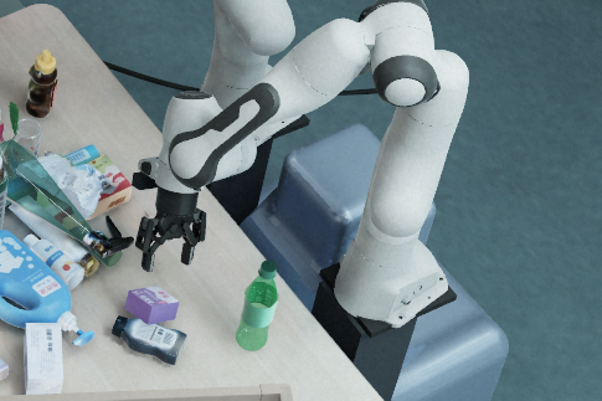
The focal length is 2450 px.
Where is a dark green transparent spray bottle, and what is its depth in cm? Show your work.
Location: (22, 175)
Edges: (21, 208), (54, 181)
Size in pixels = √((54 - 21)² + (208 - 181)²) = 43 px
Real size ≈ 8.0 cm
Distance from the camera = focal length · real size / size in pixels = 2450 · 8.0 / 43 = 455.8 cm
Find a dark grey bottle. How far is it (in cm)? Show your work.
Location: (153, 340)
Edges: (148, 354), (158, 324)
Size in pixels = √((158 - 148)² + (354 - 324)²) = 32 px
Real size ≈ 5.9 cm
Distance from the camera = focal length · real size / size in pixels = 2450 · 5.9 / 32 = 451.7 cm
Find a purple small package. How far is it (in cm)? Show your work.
Location: (164, 308)
Edges: (131, 290), (173, 319)
Size in pixels = √((173 - 131)² + (319 - 290)²) = 51 px
Real size ≈ 9.6 cm
Distance from the camera = focal length · real size / size in pixels = 2450 · 9.6 / 51 = 461.2 cm
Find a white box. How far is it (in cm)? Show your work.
Location: (42, 344)
Edges: (23, 358), (62, 358)
Size in pixels = 62 - 23 = 39 px
Real size ≈ 6.9 cm
Distance from the camera = focal length · real size / size in pixels = 2450 · 6.9 / 39 = 433.5 cm
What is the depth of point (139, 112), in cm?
489.3
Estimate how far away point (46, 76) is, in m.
4.77
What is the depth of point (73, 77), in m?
4.93
